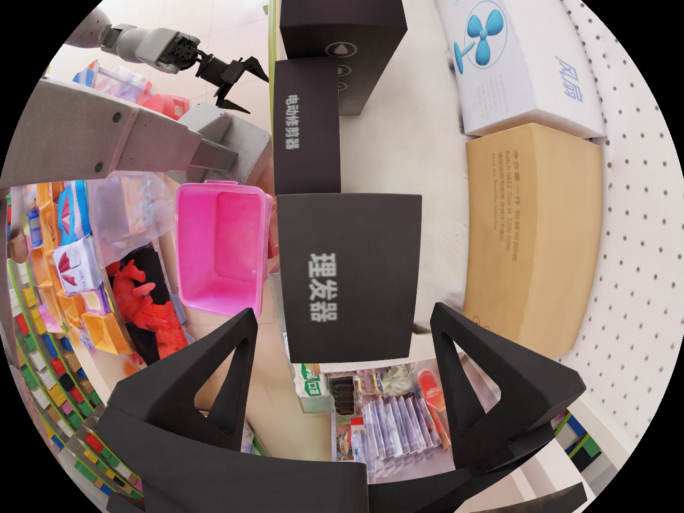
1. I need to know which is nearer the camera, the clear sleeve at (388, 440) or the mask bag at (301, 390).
The clear sleeve, I think.
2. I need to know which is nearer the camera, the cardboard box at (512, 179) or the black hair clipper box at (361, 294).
The black hair clipper box, I think.
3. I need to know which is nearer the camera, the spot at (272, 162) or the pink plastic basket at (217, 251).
The pink plastic basket at (217, 251), I think.
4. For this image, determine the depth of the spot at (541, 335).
19 cm, roughly.
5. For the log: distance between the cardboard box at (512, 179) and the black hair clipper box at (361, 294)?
roughly 19 cm
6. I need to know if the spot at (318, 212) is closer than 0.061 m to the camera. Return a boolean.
False
